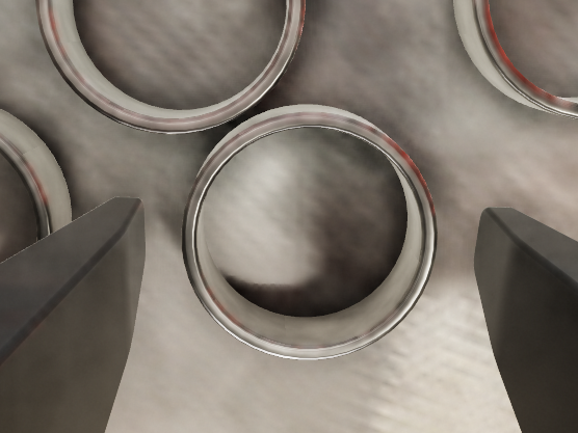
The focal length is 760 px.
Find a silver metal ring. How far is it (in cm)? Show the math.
Pixel: (238, 317)
Endpoints: (206, 158), (410, 310)
Apparent size = √((410 - 206)² + (310 - 158)²) = 254 px
Actual size ≈ 3.8 cm
Distance from the camera = focal length × actual size / apparent size = 760 × 3.8 / 254 = 11.4 cm
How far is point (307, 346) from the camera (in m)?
0.115
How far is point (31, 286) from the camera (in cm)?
7.6
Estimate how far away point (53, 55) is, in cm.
10.8
